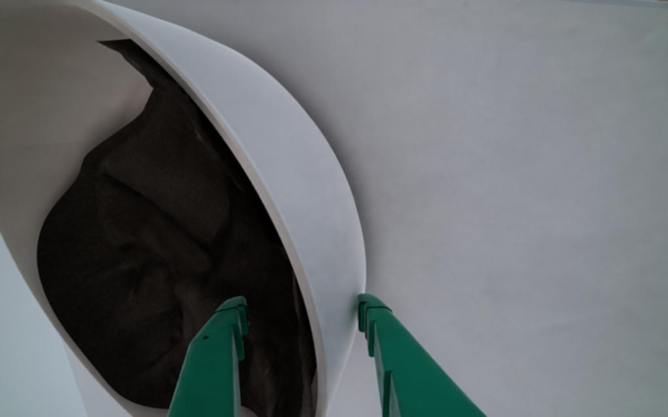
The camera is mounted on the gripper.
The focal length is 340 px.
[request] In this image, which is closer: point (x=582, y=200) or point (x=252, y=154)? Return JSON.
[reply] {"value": "point (x=252, y=154)"}
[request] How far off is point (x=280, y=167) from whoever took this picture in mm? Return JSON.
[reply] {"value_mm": 88}
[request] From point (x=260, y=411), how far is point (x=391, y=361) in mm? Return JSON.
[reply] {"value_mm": 105}
